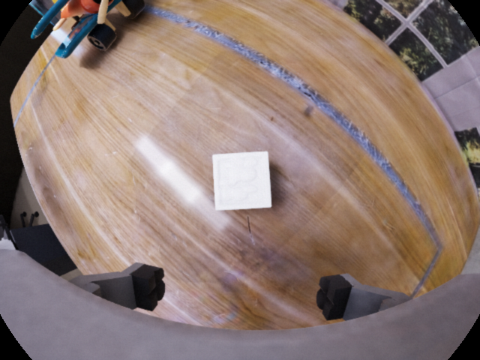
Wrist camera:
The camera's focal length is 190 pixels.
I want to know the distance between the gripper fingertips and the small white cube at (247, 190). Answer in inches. Roughly 4.1 in.
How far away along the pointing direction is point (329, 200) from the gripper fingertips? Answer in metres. 0.150 m ahead.
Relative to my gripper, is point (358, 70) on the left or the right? Right, that's it.
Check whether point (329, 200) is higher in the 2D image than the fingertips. Yes.
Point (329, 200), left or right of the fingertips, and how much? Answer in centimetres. Maybe 11.5 cm to the right.
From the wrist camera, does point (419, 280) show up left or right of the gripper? I'm going with right.
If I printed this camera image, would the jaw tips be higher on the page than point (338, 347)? Yes.
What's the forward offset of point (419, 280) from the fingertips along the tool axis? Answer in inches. About 6.0 in along the axis.
